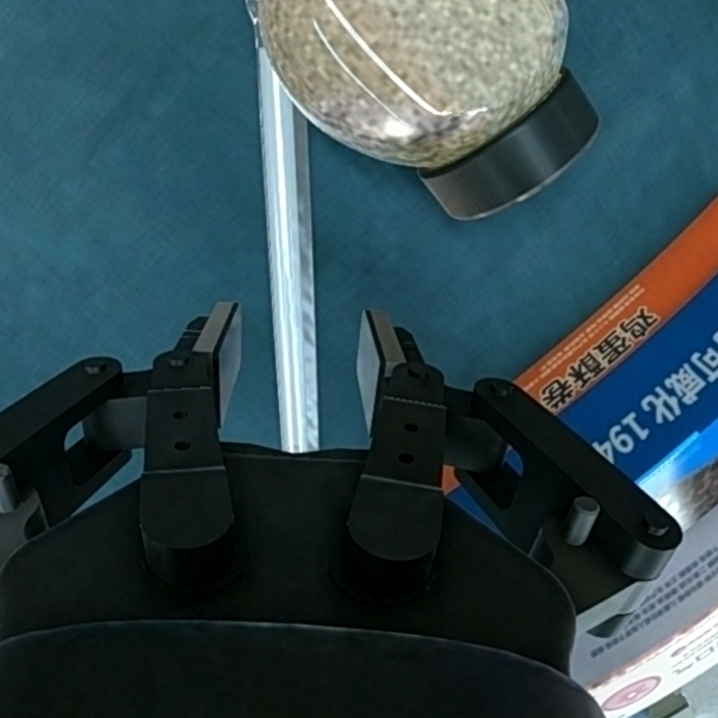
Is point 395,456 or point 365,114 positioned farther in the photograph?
point 365,114

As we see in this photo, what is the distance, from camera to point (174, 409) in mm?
86

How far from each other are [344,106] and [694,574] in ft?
0.647

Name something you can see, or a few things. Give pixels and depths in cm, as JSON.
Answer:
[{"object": "clear plastic wrapped straw", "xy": [298, 308], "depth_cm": 21.2}]

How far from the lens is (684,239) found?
218 mm

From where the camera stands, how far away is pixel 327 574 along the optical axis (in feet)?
0.216

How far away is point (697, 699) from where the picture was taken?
1.100ft

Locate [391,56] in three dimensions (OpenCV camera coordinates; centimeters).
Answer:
(1.0, -7.8, 11.9)

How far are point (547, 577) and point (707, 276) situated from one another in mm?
190

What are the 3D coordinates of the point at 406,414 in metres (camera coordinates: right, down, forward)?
(0.009, 0.010, 0.093)

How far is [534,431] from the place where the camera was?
101 millimetres

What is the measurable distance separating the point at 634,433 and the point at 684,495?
0.101 ft

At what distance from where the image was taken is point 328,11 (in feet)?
0.370

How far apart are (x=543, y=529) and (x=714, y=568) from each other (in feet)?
0.414

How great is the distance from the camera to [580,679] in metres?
0.158

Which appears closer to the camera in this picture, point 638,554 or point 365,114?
point 638,554

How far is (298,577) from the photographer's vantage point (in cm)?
6.5

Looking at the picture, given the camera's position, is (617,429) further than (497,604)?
Yes
